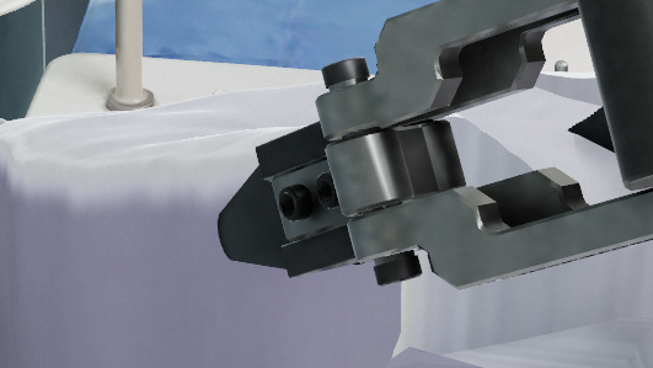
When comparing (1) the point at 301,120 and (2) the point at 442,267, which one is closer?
(2) the point at 442,267

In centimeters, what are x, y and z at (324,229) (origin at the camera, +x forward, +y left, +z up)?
(36.0, 0.0, -0.7)

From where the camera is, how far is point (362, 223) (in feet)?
1.089

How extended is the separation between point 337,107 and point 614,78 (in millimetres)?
43

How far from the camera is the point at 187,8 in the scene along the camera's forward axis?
168.0 centimetres

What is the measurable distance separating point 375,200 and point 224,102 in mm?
144

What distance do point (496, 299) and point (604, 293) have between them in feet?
0.069

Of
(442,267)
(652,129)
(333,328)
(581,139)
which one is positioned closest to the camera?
(652,129)

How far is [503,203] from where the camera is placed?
1.106 feet

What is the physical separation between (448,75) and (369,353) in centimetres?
7.4

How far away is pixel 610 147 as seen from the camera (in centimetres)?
43.2

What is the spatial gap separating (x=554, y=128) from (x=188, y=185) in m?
0.069

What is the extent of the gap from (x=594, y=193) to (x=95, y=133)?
0.099 metres

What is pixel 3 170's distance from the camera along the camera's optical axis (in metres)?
0.490

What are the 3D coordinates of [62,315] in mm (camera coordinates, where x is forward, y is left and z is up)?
(456, 48, -24)

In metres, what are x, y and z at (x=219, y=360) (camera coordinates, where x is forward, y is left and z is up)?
(0.414, 0.018, -0.029)

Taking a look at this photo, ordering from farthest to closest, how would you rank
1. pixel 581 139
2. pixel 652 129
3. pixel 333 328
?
pixel 581 139
pixel 333 328
pixel 652 129

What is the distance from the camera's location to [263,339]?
15.90 inches

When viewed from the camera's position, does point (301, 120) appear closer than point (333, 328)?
No

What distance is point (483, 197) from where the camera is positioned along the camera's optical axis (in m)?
0.328

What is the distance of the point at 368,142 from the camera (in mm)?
332

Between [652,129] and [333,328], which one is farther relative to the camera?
[333,328]

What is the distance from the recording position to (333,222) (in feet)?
1.171
